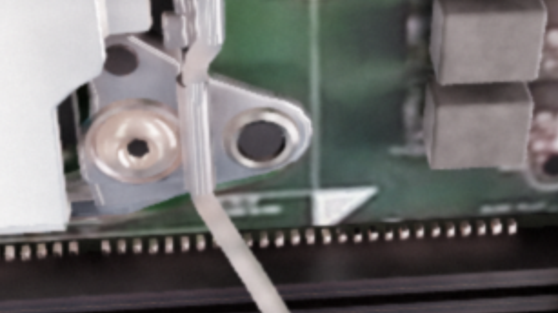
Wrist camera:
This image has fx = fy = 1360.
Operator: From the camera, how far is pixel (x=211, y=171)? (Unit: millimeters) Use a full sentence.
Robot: From the lens, pixel (x=211, y=171) is about 133 mm away.
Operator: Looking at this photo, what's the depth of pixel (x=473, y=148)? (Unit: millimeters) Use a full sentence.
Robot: Relative to the camera, pixel (x=473, y=148) sits at a depth of 135 mm.
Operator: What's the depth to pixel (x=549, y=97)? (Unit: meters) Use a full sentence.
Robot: The estimated depth of pixel (x=549, y=97) from the camera is 0.139 m.
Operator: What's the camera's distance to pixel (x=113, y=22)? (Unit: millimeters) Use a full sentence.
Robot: Pixel (x=113, y=22) is at a depth of 117 mm.
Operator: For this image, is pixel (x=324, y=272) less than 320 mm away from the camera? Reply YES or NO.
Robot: YES.
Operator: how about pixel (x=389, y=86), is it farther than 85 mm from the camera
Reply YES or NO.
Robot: YES.
